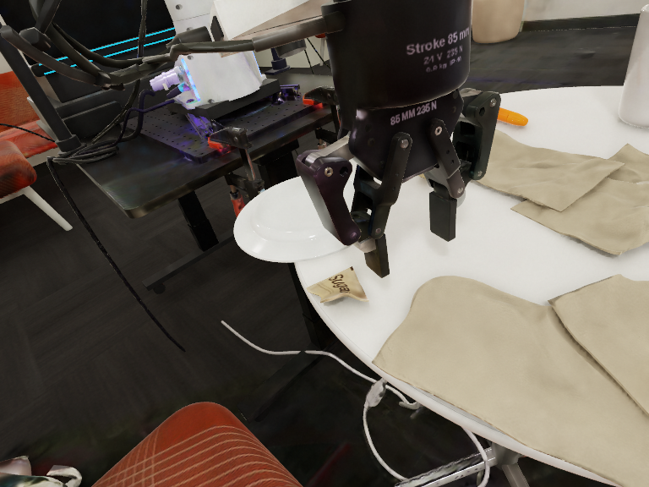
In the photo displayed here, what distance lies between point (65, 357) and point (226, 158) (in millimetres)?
1260

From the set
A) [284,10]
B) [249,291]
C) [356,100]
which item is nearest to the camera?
[356,100]

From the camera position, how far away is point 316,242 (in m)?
0.377

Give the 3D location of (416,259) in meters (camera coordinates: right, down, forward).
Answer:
(0.085, 0.015, 0.336)

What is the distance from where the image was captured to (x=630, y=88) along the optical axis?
43.3cm

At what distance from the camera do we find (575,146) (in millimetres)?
439

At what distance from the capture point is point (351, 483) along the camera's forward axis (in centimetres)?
86.3

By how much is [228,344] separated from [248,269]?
398 millimetres

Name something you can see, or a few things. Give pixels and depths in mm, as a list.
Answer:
- beige napkin (543, 410): 204 mm
- cord (62, 160): 715 mm
- brown sugar packet (343, 280): 326 mm

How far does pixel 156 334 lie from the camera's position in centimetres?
137.5

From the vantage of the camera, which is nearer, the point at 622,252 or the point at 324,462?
the point at 622,252

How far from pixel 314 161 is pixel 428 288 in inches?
5.65

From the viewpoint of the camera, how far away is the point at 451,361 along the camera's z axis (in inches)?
9.50

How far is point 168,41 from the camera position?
97.4cm

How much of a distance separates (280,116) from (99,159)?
1.199ft

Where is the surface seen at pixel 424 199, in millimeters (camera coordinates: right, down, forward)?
(114, -50, 412)

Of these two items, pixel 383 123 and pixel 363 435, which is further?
pixel 363 435

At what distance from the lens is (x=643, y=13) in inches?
15.64
